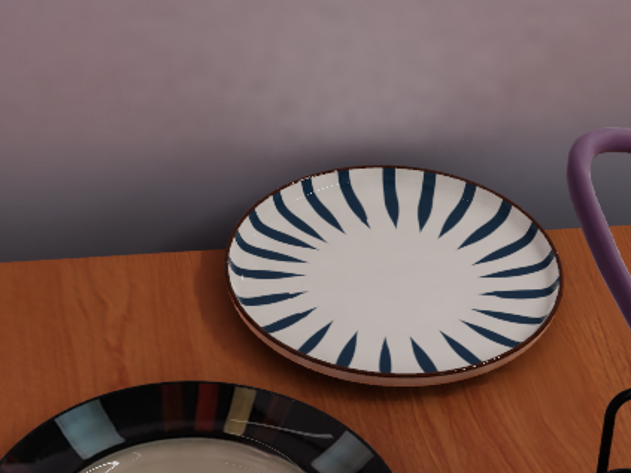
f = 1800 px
How far do you reckon the white plate near (339, 284) is from the spot at pixel (46, 161)?

207 mm

Quick one: depth of the white plate near (339, 284)?

1090 mm

What's the depth to the spot at pixel (491, 302)?

1081 mm

